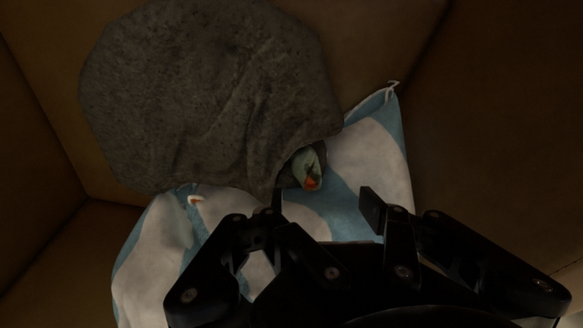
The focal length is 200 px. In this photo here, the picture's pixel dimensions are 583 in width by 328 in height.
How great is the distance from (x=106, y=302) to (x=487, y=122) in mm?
579

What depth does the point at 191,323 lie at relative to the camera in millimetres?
65

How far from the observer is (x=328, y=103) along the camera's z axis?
25.3cm

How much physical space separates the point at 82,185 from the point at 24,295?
202 millimetres

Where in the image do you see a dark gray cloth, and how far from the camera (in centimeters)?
(221,110), 21.2 centimeters

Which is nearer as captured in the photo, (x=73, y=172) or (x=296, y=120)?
(x=296, y=120)

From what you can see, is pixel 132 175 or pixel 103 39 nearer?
pixel 103 39

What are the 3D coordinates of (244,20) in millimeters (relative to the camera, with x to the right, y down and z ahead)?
(-47, -142, 201)

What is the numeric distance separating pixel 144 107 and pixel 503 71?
35.3 cm

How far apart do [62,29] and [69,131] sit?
17.1 cm

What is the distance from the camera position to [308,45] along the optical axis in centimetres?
22.3

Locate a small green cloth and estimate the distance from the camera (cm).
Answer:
(306,171), 26.0 cm

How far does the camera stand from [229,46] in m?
0.212

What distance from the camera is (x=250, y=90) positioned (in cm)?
21.1

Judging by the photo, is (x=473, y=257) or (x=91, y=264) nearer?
(x=473, y=257)

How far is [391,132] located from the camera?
9.72 inches

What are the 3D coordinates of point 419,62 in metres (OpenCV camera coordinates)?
(0.183, -0.146, 0.290)

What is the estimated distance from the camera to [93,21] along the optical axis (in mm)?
244

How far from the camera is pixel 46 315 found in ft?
1.033
